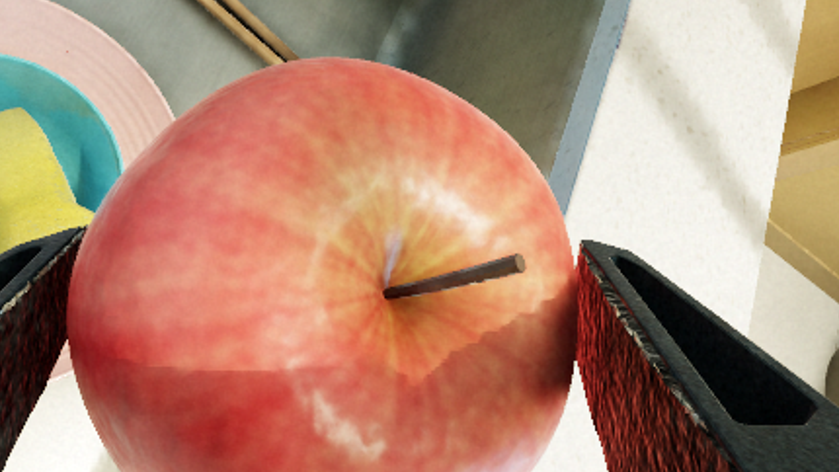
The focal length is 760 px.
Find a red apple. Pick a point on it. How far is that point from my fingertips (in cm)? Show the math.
Where the fingertips would meet: pixel (322, 284), depth ≈ 12.0 cm
Red apple: pixel (383, 348), depth ≈ 8.9 cm
Forward = object depth - fingertip depth = 8.9 - 12.0 = -3.1 cm
Right of the fingertips ≈ 0.8 cm
Down from the fingertips ≈ 0.5 cm
Straight-line distance = √(forward² + right² + down²) = √((-3.1)² + 0.8² + 0.5²) = 3.2 cm
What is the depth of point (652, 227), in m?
0.285
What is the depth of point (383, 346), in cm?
8.9
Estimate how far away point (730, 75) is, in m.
0.329
